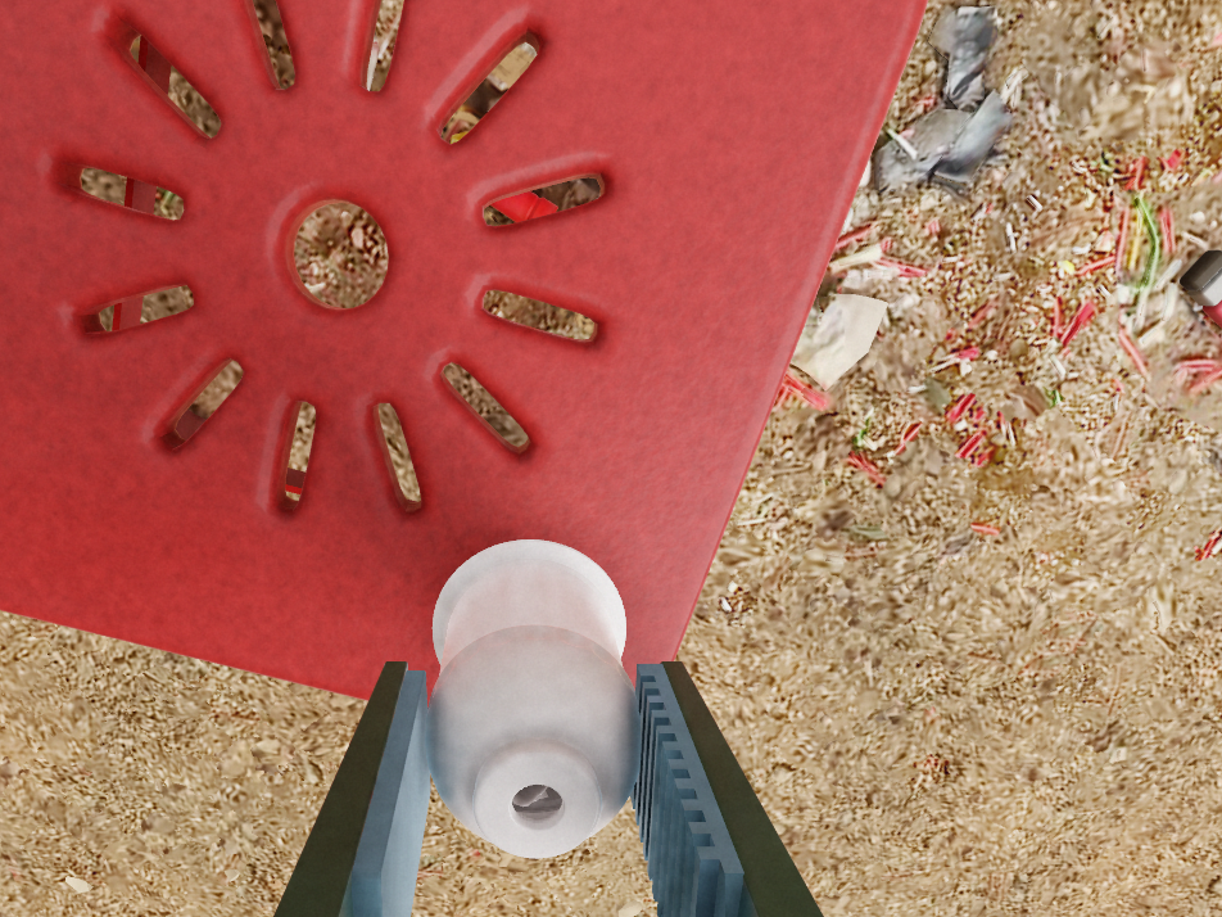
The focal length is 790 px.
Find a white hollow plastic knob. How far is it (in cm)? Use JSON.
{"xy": [481, 703], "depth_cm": 11.2}
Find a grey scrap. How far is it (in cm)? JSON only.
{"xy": [967, 36], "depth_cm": 37.3}
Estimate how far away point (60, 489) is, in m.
0.179
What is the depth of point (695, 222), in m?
0.162
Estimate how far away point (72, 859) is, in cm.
52.2
